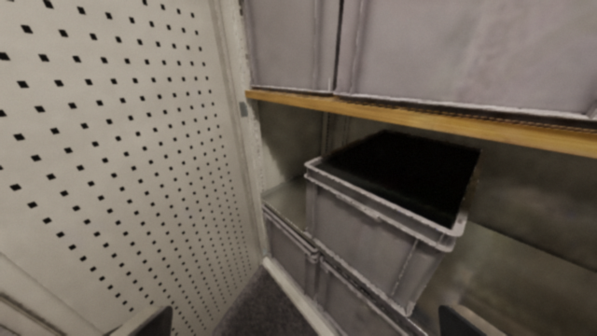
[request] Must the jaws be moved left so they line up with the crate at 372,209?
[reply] Nope.
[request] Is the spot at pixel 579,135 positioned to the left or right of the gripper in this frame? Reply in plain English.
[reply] The lateral correction needed for the spot at pixel 579,135 is to the right.
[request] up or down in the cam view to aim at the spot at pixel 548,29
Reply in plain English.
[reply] For pointing at the spot at pixel 548,29, the required shift in the wrist image is up.
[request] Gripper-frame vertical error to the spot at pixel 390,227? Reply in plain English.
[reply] The gripper's vertical error to the spot at pixel 390,227, expressed in its own frame, is 4.4 cm down.
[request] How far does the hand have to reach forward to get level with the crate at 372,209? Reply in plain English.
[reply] The axial distance from the jaws to the crate at 372,209 is 36.8 cm.
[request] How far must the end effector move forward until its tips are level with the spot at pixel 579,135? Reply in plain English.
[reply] Depth-wise, along the approach, the spot at pixel 579,135 lies in front of the fingers by 11.4 cm.
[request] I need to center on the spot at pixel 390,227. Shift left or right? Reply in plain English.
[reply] For alignment with the spot at pixel 390,227, the direction of travel is right.
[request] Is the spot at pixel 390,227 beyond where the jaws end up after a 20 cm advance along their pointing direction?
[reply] Yep.
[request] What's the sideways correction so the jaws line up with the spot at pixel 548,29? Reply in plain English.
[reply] To be in line with the spot at pixel 548,29, the fingertips should slide 27.3 cm right.
